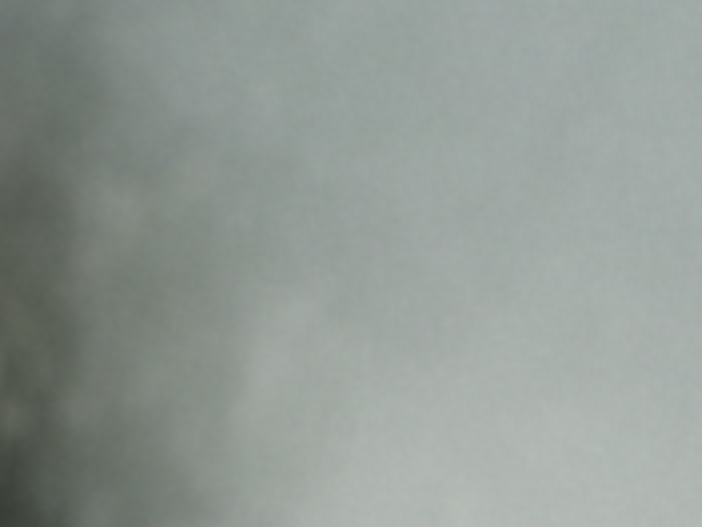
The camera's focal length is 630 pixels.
What's the depth to the surface at <249, 525>, in cm? Reply in plain English.
Answer:
Maybe 9.4 centimeters.
closest to cam between the surface at <45, 489> and the surface at <221, 277>? Reply in plain English.
Answer:
The surface at <221, 277>, I think.
Which is closer to the camera if you compare the surface at <476, 177> and the surface at <5, 281>? Reply in plain English.
Answer:
The surface at <476, 177>, by the look of it.
Where along the depth axis is the surface at <133, 193>, counting from the camera, in cm? Reply in plain English.
Answer:
The surface at <133, 193> sits about 7.2 centimeters away.
Please report the distance between the lens and the surface at <536, 369>. (Unit: cm) Reply in plain English.
Answer:
The camera is 6.4 centimeters from the surface at <536, 369>.
Tell me how far it is between the surface at <45, 489> and the surface at <476, 177>. (Unit: cm) Reply in plain English.
Answer:
Best guess: 11.4 centimeters.
